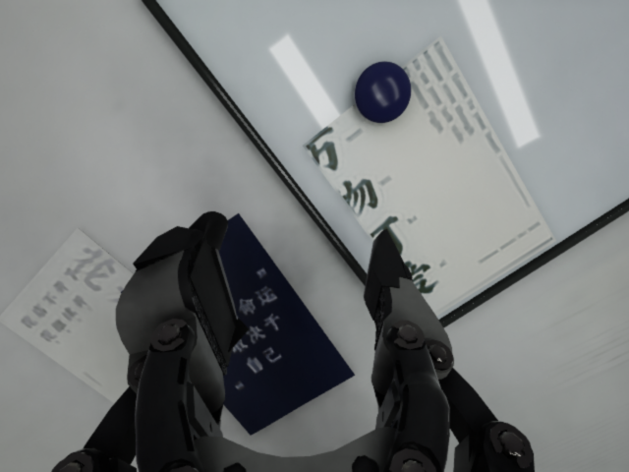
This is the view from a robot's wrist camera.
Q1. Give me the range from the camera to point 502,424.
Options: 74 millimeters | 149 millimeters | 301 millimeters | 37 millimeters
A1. 74 millimeters

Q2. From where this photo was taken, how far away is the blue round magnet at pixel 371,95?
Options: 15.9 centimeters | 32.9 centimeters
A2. 15.9 centimeters

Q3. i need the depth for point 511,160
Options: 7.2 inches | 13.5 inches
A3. 7.2 inches

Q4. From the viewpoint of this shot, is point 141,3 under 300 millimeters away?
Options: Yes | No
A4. Yes

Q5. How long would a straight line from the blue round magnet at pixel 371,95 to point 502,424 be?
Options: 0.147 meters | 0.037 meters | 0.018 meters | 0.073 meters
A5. 0.147 meters

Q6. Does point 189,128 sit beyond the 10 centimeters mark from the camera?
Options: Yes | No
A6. Yes

